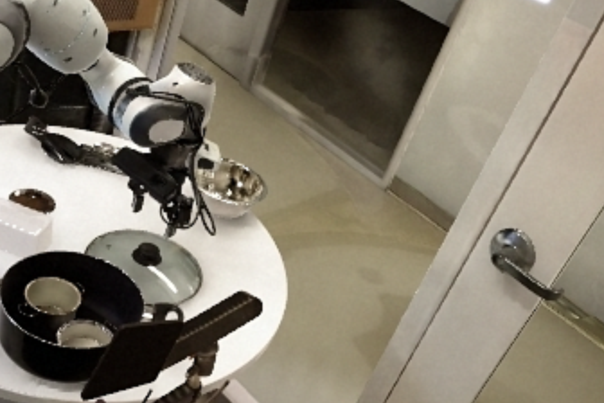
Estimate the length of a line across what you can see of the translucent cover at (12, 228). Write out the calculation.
Real span: about 10.0 cm
Edges: (4, 251), (22, 205)
Apparent span = sqrt((22 - 4)^2 + (251 - 205)^2) = 49 px
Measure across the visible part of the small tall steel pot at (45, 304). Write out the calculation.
Real span: about 9.2 cm
Edges: (25, 297), (75, 316)
Apparent span = sqrt((75 - 25)^2 + (316 - 297)^2) = 53 px
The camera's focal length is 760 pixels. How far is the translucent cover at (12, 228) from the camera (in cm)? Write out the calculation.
Depth = focal length * real span / apparent span = 760 * 10.0 / 49 = 155.1 cm
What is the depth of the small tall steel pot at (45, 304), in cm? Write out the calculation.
Depth = focal length * real span / apparent span = 760 * 9.2 / 53 = 131.9 cm
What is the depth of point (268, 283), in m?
1.656
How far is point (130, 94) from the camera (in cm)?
124.9
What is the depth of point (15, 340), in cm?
121.6
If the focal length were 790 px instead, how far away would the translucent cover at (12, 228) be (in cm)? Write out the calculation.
Depth = focal length * real span / apparent span = 790 * 10.0 / 49 = 161.2 cm
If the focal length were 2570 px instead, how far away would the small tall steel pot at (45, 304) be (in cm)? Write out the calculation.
Depth = focal length * real span / apparent span = 2570 * 9.2 / 53 = 446.1 cm
